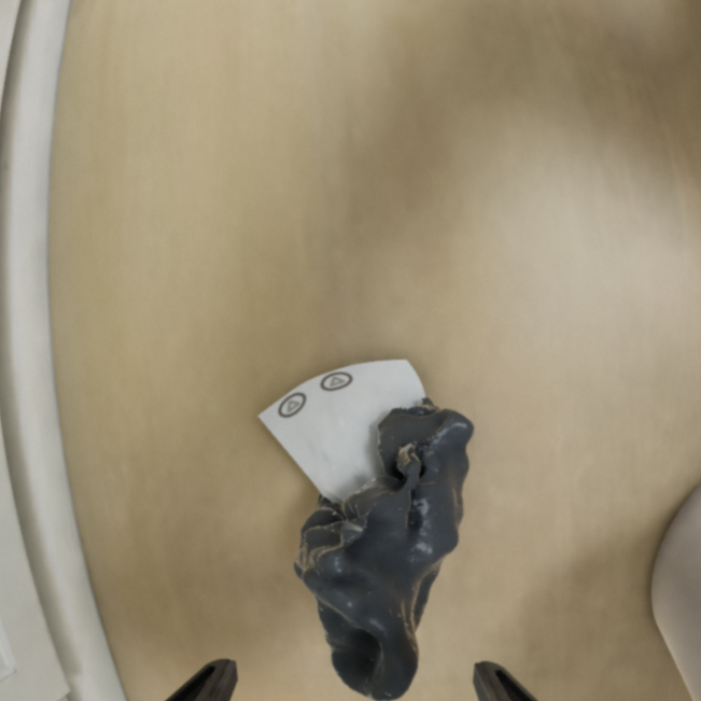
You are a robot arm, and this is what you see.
As far as I can tell, the surface at x=202, y=456 is 375 millimeters from the camera.
The camera sees the surface at x=585, y=583 at a depth of 319 millimeters.
The camera depth at the surface at x=17, y=629 is 291 millimeters.
